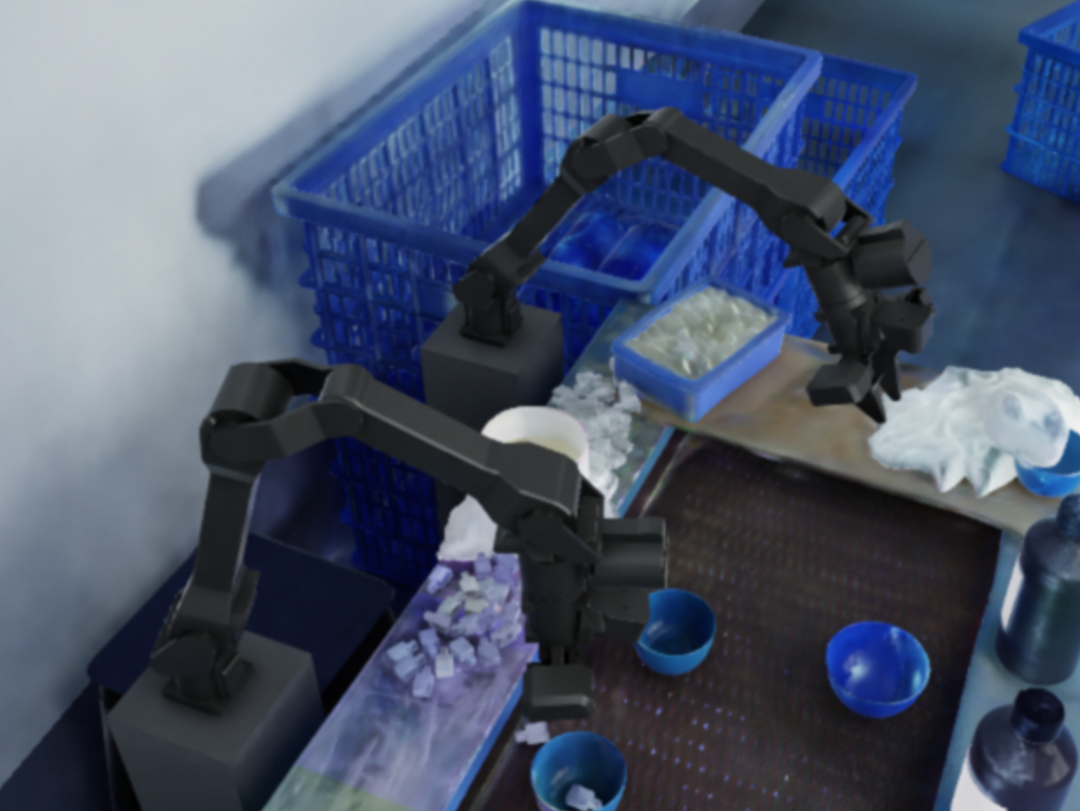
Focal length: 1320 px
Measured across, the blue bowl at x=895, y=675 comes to 0.10 m.
